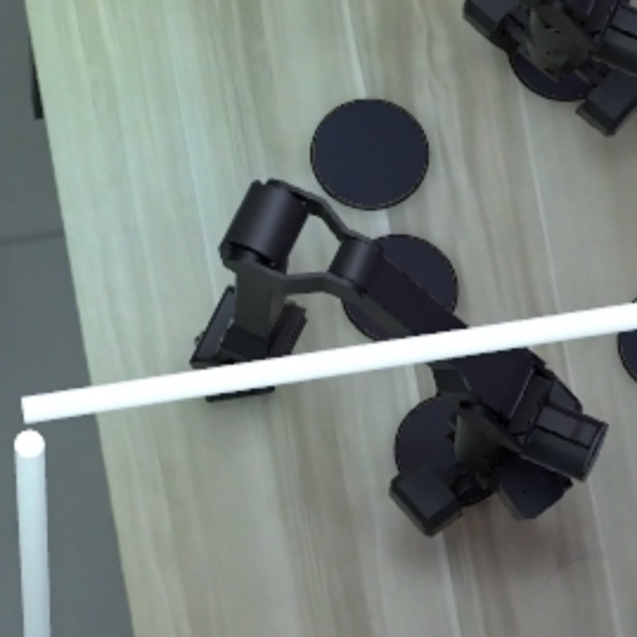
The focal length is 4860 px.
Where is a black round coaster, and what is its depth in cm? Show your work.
Pixel: (361, 155)
Edge pixels: (310, 155), (428, 155)
Span in the image = 428 - 310 = 118 px
Real span ~ 11.1 cm
Depth = focal length * real span / span in the image = 4860 * 11.1 / 118 = 457.2 cm
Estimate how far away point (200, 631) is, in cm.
445.0
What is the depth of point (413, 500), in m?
4.374
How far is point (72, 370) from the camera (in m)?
5.306
